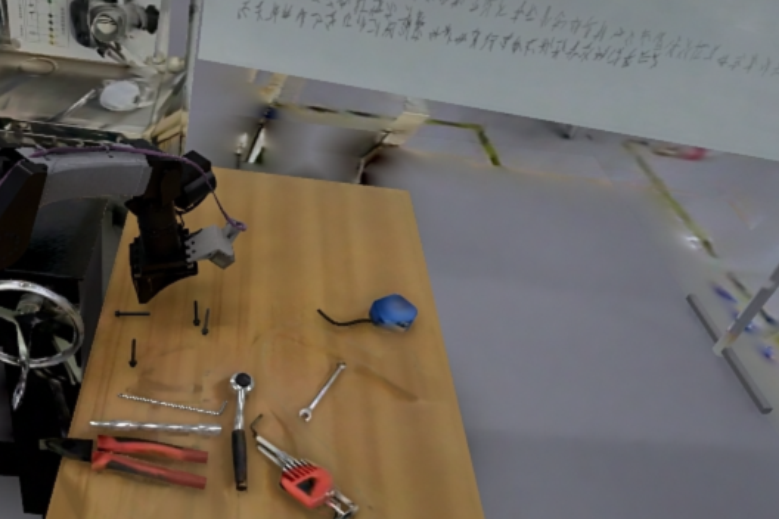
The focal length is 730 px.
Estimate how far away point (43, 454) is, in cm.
144.7
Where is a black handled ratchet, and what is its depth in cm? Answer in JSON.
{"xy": [241, 474], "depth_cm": 97.1}
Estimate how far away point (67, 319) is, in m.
1.210
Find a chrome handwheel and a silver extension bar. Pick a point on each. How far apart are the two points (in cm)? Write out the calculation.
Chrome handwheel: at (21, 316), depth ≈ 111.8 cm
Silver extension bar: at (204, 429), depth ≈ 102.5 cm
Difference in the image plane ≈ 32.8 cm
Depth difference = 111.8 - 102.5 = 9.3 cm
Total distance = sqrt(difference in the image plane^2 + depth difference^2) = sqrt(32.8^2 + 9.3^2) = 34.1 cm
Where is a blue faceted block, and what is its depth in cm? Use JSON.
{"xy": [384, 313], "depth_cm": 123.3}
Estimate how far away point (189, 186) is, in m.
1.067
